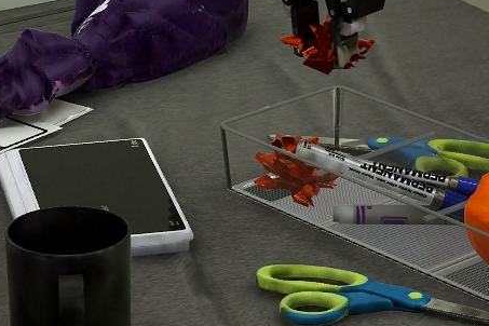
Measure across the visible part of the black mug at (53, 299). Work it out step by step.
Physical size ≈ 8.0 cm
Opposite edges: (8, 300), (131, 298)
Size in pixels = √((131 − 8)² + (300 − 298)²) = 123 px
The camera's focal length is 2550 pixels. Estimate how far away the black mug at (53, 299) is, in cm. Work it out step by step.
Distance from the camera = focal length × physical size / size in pixels = 2550 × 8.0 / 123 = 165.9 cm
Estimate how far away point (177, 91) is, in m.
2.187
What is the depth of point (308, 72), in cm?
222.0
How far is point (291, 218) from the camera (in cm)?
193.3
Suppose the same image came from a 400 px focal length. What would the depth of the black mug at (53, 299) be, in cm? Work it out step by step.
Distance from the camera = focal length × physical size / size in pixels = 400 × 8.0 / 123 = 26.0 cm
